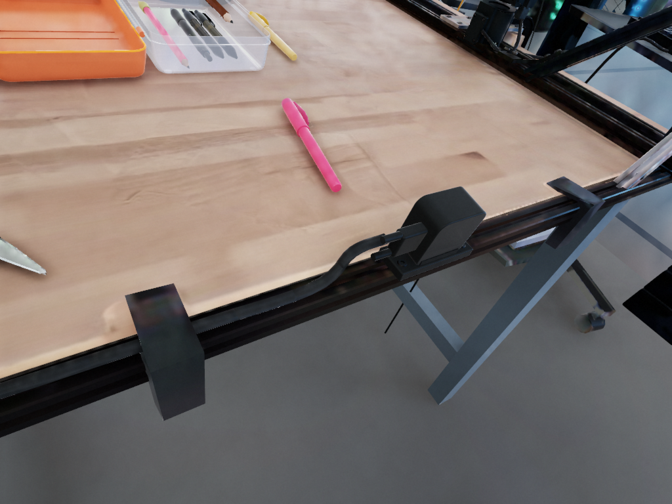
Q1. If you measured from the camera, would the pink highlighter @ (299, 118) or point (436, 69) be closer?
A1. pink highlighter @ (299, 118)

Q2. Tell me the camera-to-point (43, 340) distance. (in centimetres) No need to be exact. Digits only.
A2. 21

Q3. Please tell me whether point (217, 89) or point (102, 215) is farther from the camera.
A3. point (217, 89)

